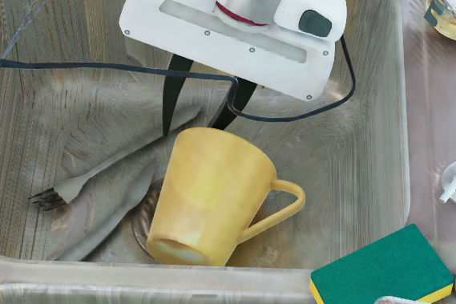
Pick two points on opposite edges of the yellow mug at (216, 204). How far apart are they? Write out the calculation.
Actual size ≈ 11.7 cm
Edge pixels: (161, 188), (278, 222)
Size in the image = √((278 − 161)² + (222 − 188)²) = 122 px
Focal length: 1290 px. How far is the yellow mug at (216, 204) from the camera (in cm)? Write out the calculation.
Distance from the camera = focal length × actual size ÷ size in the image = 1290 × 11.7 ÷ 122 = 123.7 cm
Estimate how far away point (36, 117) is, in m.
1.35
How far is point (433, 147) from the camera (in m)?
1.11
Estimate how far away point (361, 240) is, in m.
1.27
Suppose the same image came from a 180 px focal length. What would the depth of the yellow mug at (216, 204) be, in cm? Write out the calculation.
Distance from the camera = focal length × actual size ÷ size in the image = 180 × 11.7 ÷ 122 = 17.3 cm
